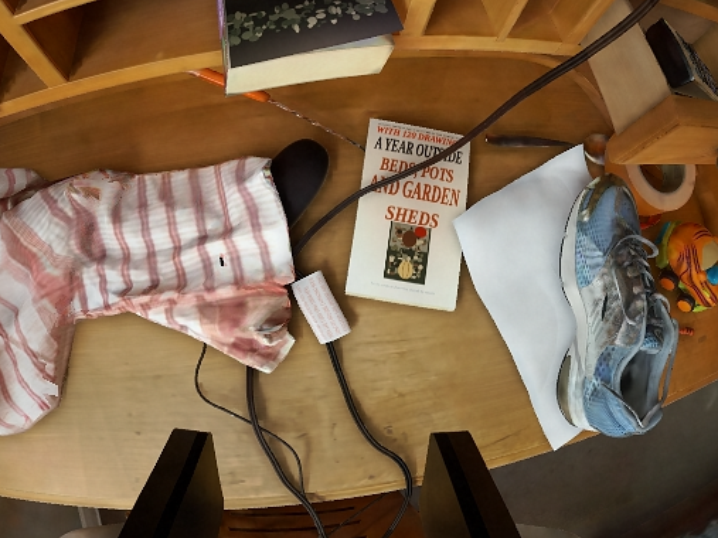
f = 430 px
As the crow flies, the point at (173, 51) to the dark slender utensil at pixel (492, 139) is 330 mm.
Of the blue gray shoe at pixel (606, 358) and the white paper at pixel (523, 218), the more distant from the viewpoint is the white paper.
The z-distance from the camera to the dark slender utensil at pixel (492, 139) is 438 mm.
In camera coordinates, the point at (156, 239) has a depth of 382 mm.
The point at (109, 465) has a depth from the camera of 350 mm.
